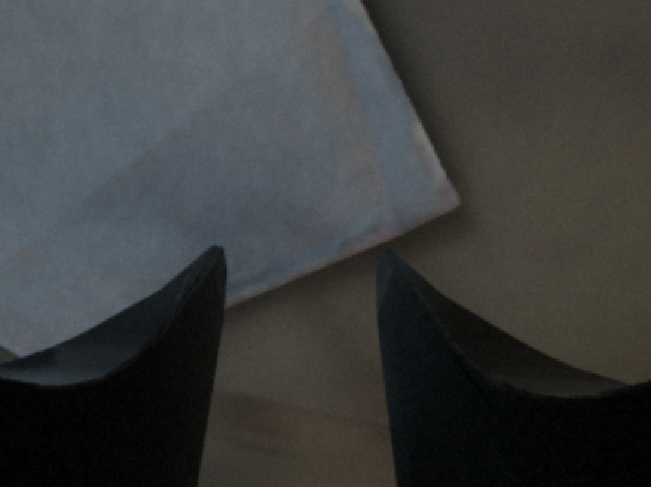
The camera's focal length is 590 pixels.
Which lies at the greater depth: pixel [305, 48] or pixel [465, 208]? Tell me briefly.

Pixel [465, 208] is deeper.

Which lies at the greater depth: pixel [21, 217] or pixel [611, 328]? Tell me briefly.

Pixel [611, 328] is deeper.

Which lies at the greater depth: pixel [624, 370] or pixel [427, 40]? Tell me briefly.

Pixel [624, 370] is deeper.

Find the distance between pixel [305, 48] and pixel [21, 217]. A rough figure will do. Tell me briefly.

It's about 4 in.

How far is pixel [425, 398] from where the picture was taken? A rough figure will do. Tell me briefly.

Close to 4 in.

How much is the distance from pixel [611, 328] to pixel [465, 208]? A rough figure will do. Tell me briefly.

roughly 3 in

